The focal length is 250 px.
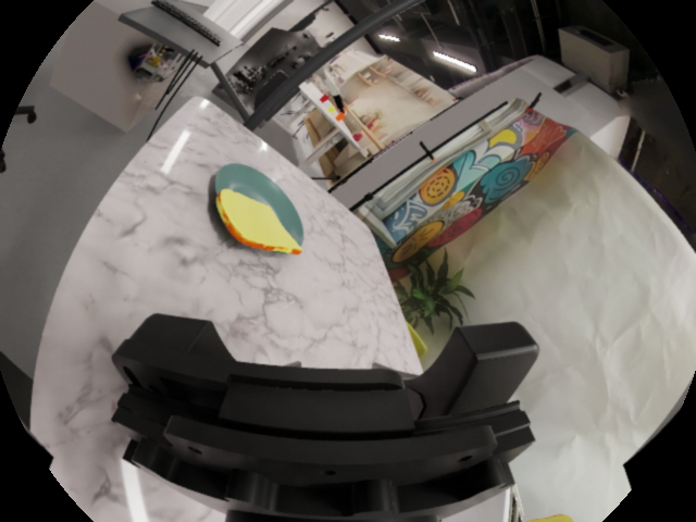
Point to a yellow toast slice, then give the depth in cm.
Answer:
[266,232], 32.4 cm

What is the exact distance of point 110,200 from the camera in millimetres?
172

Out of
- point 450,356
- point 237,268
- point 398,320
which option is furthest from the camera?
point 398,320

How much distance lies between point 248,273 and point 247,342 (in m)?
0.094

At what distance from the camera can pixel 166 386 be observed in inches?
1.42

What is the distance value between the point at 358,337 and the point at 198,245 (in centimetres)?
30.6

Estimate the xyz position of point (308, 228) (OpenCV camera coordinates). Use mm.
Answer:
(-81, -66, 507)

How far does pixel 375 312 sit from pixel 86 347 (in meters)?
0.519

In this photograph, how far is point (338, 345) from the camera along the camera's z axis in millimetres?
378

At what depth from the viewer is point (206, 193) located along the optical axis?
308mm

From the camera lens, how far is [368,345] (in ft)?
1.473

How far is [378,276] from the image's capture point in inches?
27.53

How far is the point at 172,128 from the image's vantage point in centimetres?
29.7

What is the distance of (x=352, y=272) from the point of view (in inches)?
22.48

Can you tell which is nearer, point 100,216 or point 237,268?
point 100,216

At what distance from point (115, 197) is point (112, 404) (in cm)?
20.2

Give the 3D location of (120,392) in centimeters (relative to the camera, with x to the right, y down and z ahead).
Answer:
(-16.9, 9.7, 11.3)

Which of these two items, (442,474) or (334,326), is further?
(334,326)
